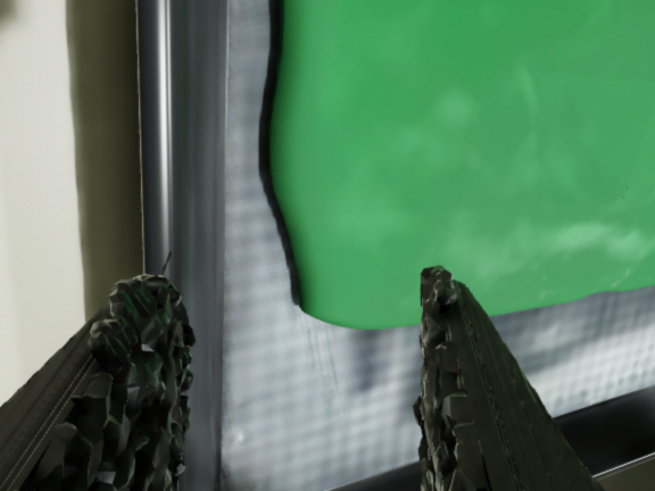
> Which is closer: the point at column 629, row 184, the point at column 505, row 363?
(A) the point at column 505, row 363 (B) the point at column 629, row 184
A
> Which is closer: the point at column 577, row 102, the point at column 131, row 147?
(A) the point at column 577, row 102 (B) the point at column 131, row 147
B
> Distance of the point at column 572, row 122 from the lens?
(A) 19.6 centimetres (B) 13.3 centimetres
A
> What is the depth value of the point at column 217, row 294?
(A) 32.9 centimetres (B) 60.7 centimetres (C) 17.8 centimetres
C
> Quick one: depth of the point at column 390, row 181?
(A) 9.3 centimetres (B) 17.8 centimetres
B
